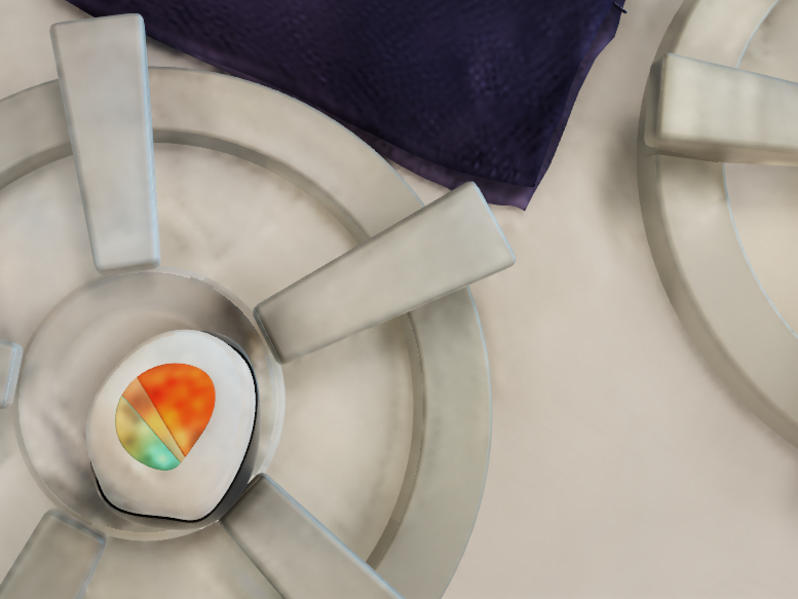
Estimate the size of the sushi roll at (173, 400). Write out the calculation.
Physical size ≈ 3.4 cm
Edge pixels: (173, 331), (173, 530)
Size in the image = 530 - 331 = 199 px
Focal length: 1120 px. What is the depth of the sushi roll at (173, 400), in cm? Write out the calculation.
Depth = focal length * physical size / size in the image = 1120 * 3.4 / 199 = 19.1 cm
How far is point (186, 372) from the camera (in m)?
0.176
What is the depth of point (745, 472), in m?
0.222
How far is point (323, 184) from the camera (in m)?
0.218
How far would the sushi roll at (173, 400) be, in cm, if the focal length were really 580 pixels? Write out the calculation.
Depth = focal length * physical size / size in the image = 580 * 3.4 / 199 = 9.9 cm
